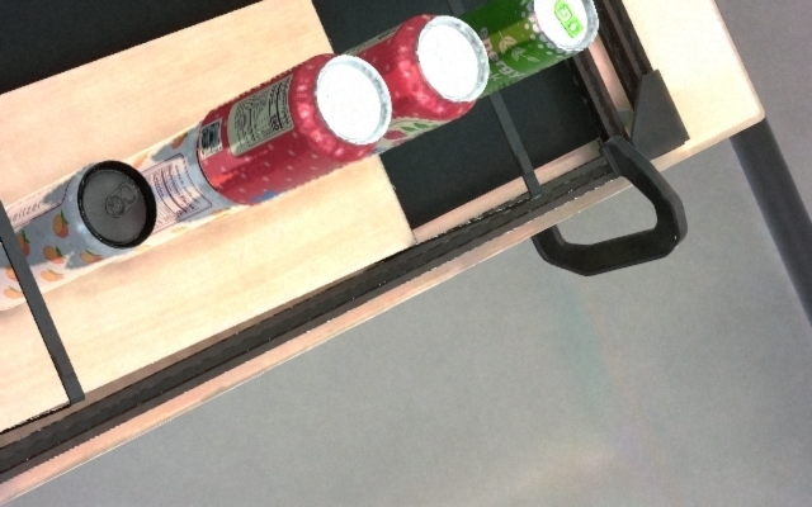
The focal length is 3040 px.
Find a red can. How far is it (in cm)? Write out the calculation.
Location: (250, 151)
Opposite edges: (269, 78), (319, 178)
Size in the image = √((319 - 269)² + (178 - 78)²) = 112 px
Real size ≈ 6.6 cm
Distance = focal length · real size / size in the image = 3040 · 6.6 / 112 = 179.1 cm
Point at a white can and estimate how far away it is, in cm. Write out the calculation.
Location: (84, 211)
Opposite edges: (66, 176), (106, 263)
Size in the image = √((106 - 66)² + (263 - 176)²) = 96 px
Real size ≈ 5.7 cm
Distance = focal length · real size / size in the image = 3040 · 5.7 / 96 = 180.5 cm
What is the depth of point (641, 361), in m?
3.45
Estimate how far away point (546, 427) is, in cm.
333.8
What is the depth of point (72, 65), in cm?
203.9
